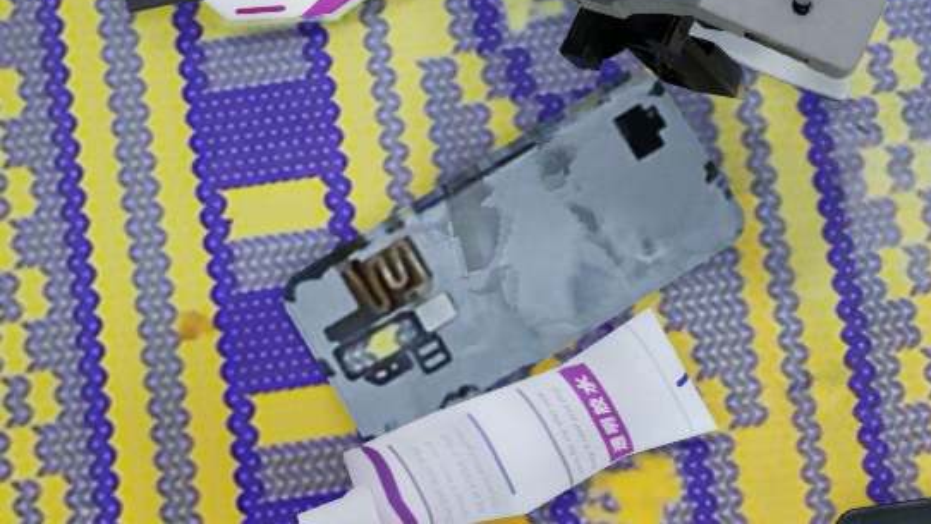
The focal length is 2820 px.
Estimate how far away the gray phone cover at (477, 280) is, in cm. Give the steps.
Physical size ≈ 16.1 cm
Endpoints: (326, 374), (700, 144)
Size in the image = √((700 - 326)² + (374 - 144)²) = 439 px
Depth = focal length · physical size / size in the image = 2820 · 16.1 / 439 = 103.4 cm
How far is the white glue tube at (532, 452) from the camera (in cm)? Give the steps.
Physical size ≈ 4.3 cm
Endpoints: (502, 388), (554, 497)
Size in the image = √((554 - 502)² + (497 - 388)²) = 121 px
Depth = focal length · physical size / size in the image = 2820 · 4.3 / 121 = 100.2 cm
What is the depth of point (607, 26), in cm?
96.4
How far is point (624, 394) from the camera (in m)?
1.00
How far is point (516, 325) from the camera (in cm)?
102.8
